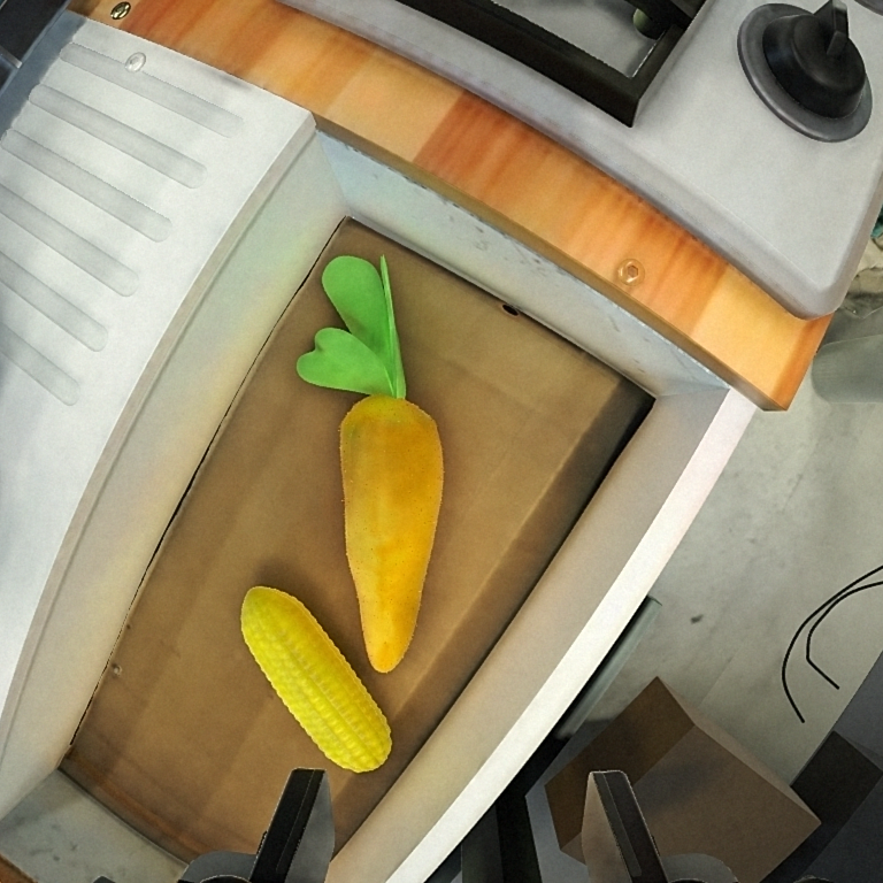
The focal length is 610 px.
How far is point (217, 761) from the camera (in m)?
0.253
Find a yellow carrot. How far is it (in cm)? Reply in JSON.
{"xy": [407, 484], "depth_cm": 21.3}
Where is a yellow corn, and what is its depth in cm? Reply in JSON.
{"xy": [342, 732], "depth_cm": 22.1}
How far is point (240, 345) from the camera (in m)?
0.221
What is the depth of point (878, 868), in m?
0.610
